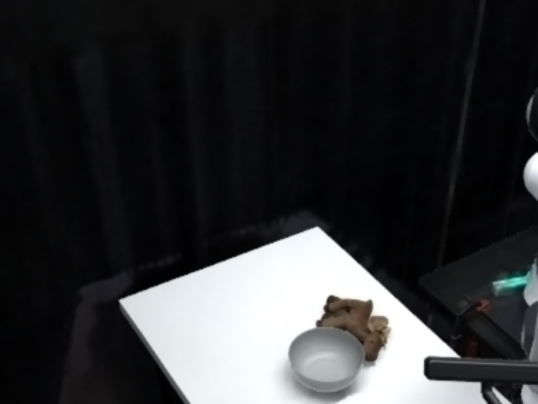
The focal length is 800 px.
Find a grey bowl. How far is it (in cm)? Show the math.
Location: (323, 349)
Endpoints: (289, 359), (363, 359)
Span in the image = 363 - 289 = 74 px
True span ~ 16.7 cm
Distance = focal length * true span / span in the image = 800 * 16.7 / 74 = 180.5 cm
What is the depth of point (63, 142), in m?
1.946
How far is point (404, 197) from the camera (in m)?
2.670
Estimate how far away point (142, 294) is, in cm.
202.6
